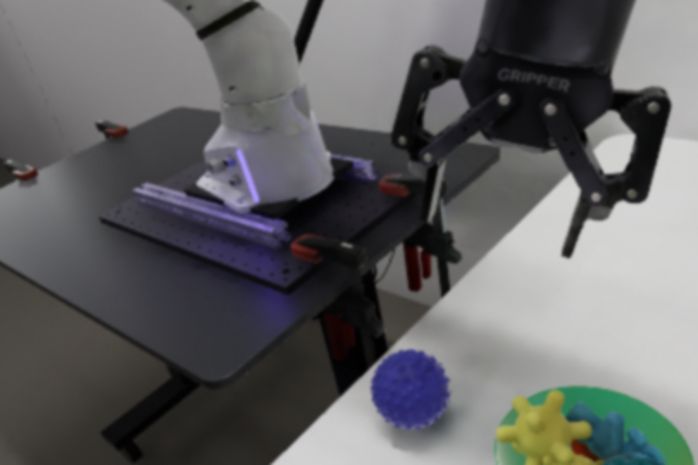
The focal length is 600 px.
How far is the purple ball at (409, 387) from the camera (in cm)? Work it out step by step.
Actual size ≈ 8.3 cm
Endpoints: (392, 354), (429, 426)
Apparent size = √((429 - 392)² + (426 - 354)²) = 81 px
Distance = focal length · actual size / apparent size = 600 · 8.3 / 81 = 61.5 cm
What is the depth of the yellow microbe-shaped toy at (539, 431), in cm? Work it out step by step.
Actual size ≈ 7.5 cm
Endpoints: (512, 400), (569, 464)
Apparent size = √((569 - 512)² + (464 - 400)²) = 86 px
Distance = focal length · actual size / apparent size = 600 · 7.5 / 86 = 52.3 cm
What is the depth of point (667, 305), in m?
0.742
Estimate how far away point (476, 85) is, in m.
0.342
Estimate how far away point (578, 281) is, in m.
0.812
